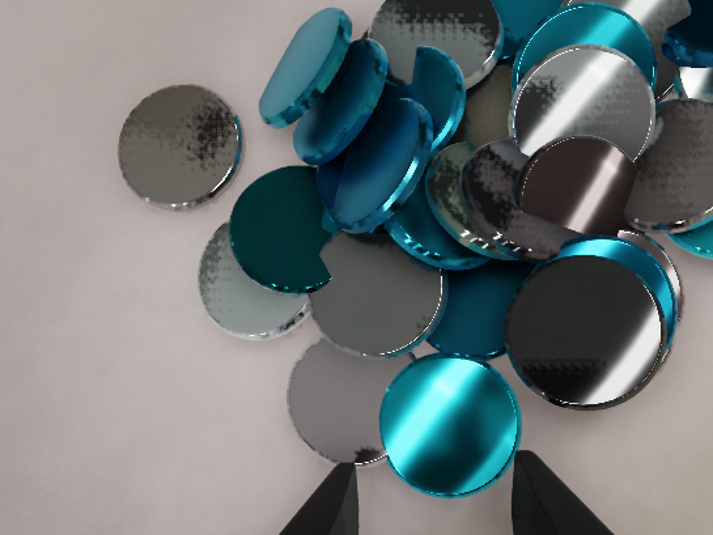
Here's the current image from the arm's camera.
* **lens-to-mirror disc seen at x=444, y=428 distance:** 118 millimetres
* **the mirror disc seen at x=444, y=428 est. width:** 27 millimetres
